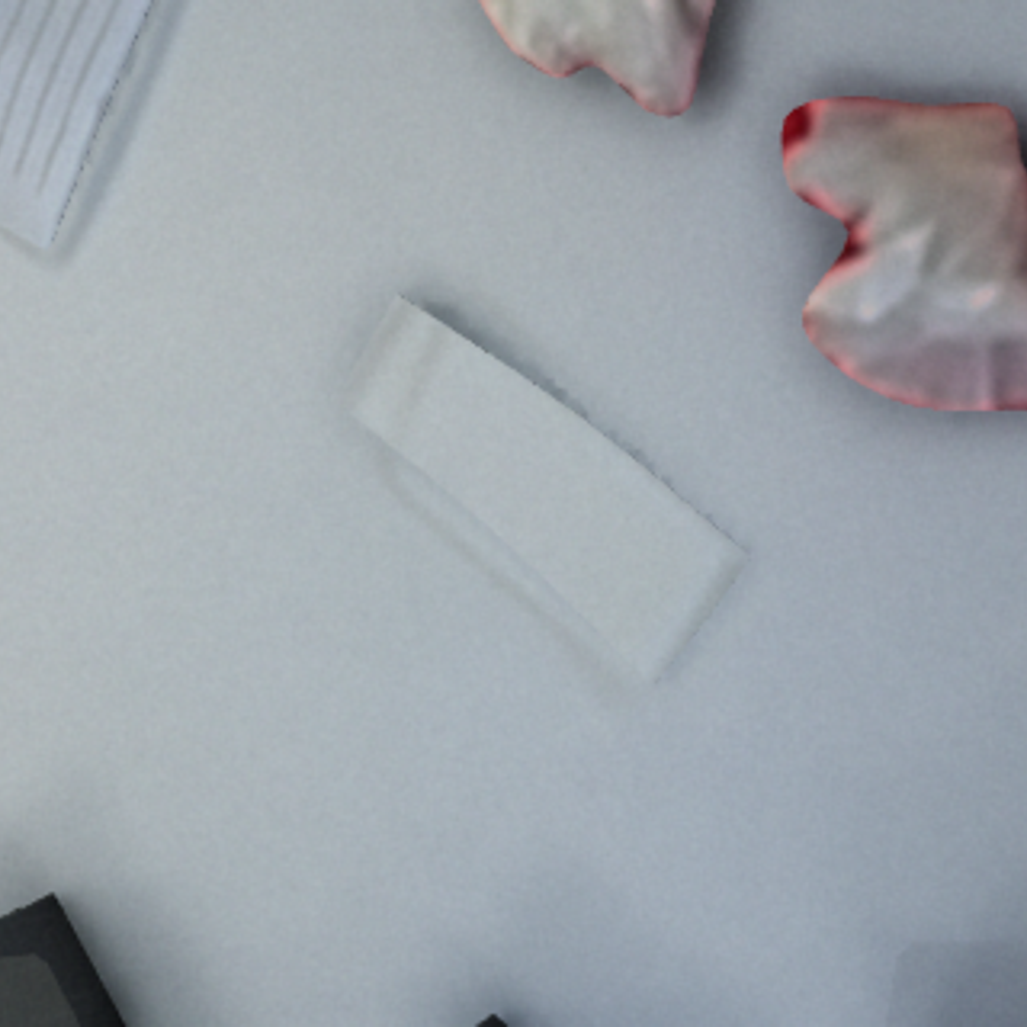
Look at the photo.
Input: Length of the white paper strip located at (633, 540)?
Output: around 7.2 centimetres
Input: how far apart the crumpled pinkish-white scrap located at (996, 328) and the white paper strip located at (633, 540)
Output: around 6.4 centimetres
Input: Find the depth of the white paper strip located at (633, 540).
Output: around 26.5 centimetres
